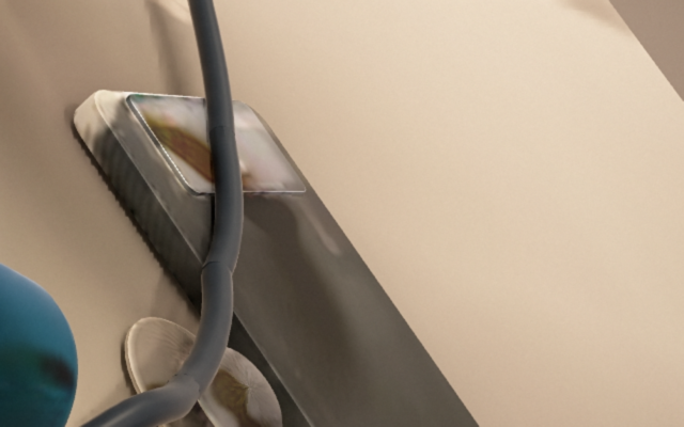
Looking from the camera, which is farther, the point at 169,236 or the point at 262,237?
the point at 262,237

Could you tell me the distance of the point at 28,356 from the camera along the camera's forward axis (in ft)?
0.891

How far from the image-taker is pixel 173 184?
1.364ft

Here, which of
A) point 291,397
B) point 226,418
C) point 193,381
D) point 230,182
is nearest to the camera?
point 193,381

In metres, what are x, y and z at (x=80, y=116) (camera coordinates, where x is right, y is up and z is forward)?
(-0.053, 0.020, 0.415)

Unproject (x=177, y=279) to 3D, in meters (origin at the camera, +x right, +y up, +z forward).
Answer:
(-0.033, -0.013, 0.403)

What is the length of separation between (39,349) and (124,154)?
13.8 centimetres

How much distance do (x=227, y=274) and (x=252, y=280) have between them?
0.99 inches

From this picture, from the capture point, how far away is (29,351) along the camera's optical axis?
0.272 m

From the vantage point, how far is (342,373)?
41.7 cm

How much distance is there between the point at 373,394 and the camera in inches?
16.62

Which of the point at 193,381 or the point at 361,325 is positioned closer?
the point at 193,381

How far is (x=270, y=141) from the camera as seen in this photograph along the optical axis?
0.469m

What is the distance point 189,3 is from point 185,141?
0.201ft

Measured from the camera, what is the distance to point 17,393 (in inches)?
10.61

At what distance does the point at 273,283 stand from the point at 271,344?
2.3cm

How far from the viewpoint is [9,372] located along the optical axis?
0.267 metres
